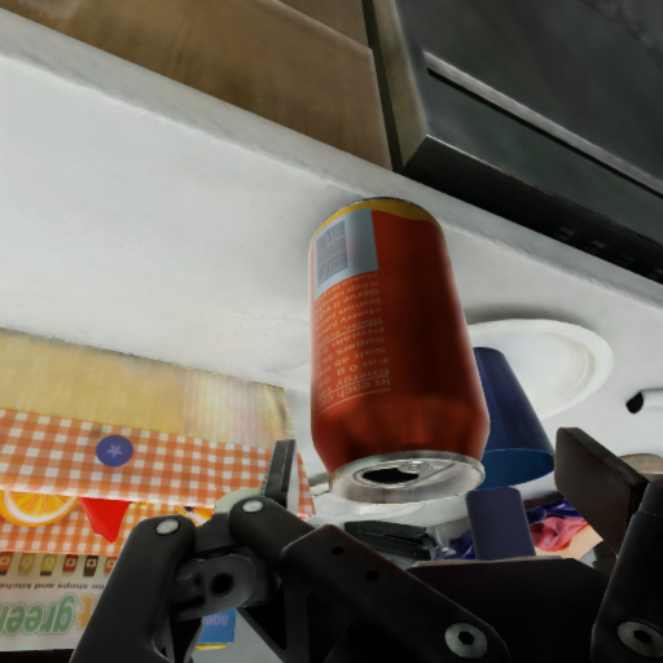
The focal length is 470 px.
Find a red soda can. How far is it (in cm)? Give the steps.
Position in the image: (378, 277)
Opposite edges: (394, 198), (402, 504)
Size in the image = sqrt((402 - 394)^2 + (504 - 198)^2) = 306 px
Physical size ≈ 12.6 cm
Depth = focal length * physical size / size in the image = 470 * 12.6 / 306 = 19.4 cm
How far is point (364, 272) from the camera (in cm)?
18.0
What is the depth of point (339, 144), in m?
0.25
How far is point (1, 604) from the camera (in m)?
0.40
